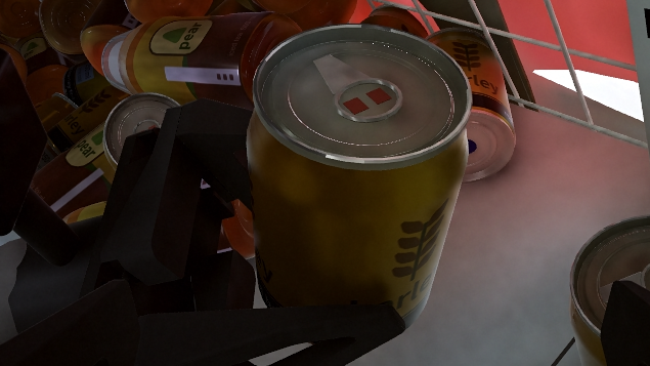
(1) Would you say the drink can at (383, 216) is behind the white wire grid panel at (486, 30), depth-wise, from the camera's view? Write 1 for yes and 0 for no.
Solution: 0
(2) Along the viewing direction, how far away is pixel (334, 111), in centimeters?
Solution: I'd estimate 16.8 centimeters.
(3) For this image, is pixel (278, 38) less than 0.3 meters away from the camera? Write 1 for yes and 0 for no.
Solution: 0
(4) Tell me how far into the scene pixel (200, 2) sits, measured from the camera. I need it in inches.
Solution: About 19.8 inches from the camera.
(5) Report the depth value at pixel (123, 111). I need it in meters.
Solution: Close to 0.429 meters.
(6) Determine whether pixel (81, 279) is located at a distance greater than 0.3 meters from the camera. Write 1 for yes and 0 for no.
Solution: 0
